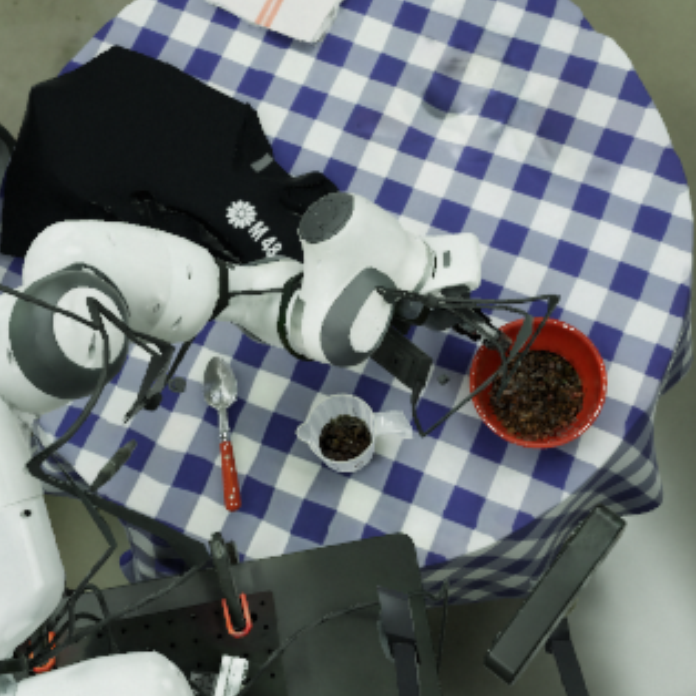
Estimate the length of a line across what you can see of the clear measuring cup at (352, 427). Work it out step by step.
Actual span ≈ 9.1 cm
Edge pixels: (333, 394), (370, 458)
Apparent span = √((370 − 333)² + (458 − 394)²) = 74 px
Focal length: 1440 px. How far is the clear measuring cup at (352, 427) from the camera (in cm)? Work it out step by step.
Distance from the camera = focal length × actual span ÷ apparent span = 1440 × 9.1 ÷ 74 = 177.1 cm
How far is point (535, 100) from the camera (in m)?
1.949
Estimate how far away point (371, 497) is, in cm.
174.8
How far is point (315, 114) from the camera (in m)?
1.949
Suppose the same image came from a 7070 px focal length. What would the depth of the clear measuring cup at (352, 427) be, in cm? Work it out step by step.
Distance from the camera = focal length × actual span ÷ apparent span = 7070 × 9.1 ÷ 74 = 869.4 cm
